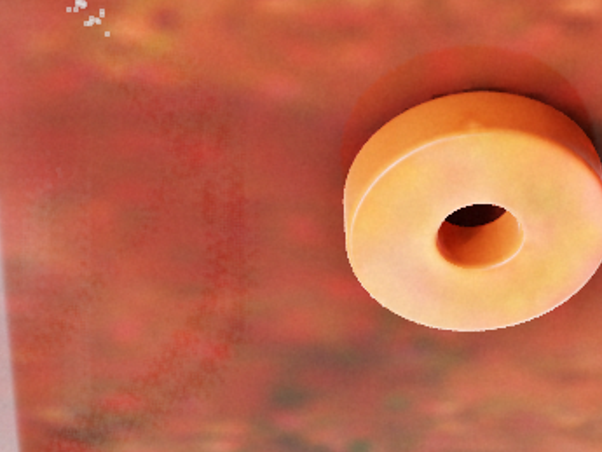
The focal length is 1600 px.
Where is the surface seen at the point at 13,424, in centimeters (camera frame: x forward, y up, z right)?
(21.5, -2.7, -3.9)

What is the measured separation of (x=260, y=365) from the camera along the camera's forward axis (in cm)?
20.9

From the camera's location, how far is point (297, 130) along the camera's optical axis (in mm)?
184

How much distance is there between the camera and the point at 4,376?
0.209 meters

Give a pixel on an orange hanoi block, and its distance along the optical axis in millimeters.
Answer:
(431, 274), 187 millimeters

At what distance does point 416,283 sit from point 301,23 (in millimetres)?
34

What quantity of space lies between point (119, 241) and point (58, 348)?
2.0cm

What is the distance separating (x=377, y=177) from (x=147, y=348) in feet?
0.149

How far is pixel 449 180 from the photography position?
0.178m

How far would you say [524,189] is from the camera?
0.179 metres

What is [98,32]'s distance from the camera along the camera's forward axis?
175 millimetres

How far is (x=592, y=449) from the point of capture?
8.69 inches

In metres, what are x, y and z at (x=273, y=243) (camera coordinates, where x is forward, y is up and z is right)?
(0.195, -0.002, -0.003)

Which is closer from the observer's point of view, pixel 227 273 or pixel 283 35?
pixel 283 35

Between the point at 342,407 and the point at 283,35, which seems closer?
the point at 283,35

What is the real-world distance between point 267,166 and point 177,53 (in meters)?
0.019

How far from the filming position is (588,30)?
17.6 cm

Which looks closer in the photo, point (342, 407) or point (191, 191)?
point (191, 191)
